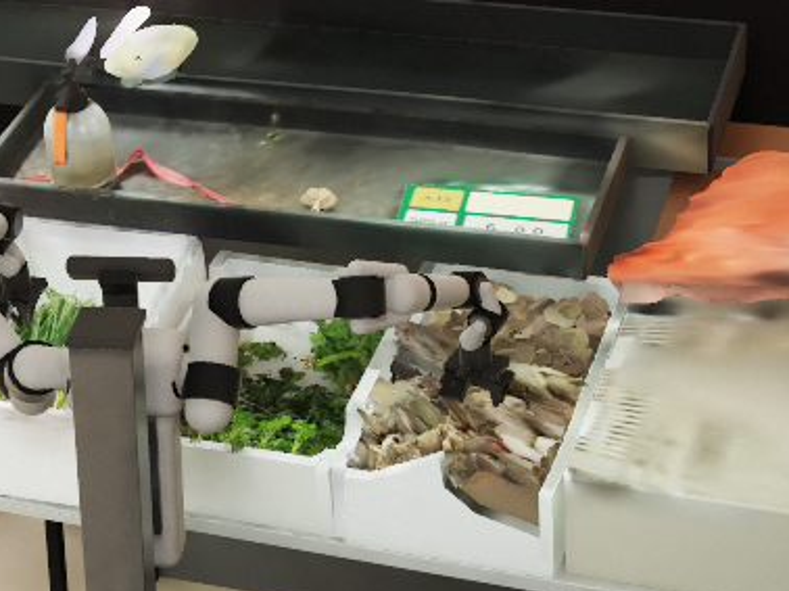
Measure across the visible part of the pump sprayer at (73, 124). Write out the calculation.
Physical size ~ 12.6 cm
Edge pixels: (44, 130), (108, 119)
Apparent size = sqrt((108 - 44)**2 + (130 - 119)**2) = 65 px
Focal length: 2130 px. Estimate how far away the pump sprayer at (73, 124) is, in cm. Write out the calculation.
Distance = focal length * physical size / apparent size = 2130 * 12.6 / 65 = 412.9 cm
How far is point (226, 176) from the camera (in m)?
4.192
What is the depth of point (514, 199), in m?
4.018
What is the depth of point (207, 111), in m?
4.347
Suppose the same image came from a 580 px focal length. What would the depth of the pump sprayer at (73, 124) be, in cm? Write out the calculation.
Distance = focal length * physical size / apparent size = 580 * 12.6 / 65 = 112.4 cm
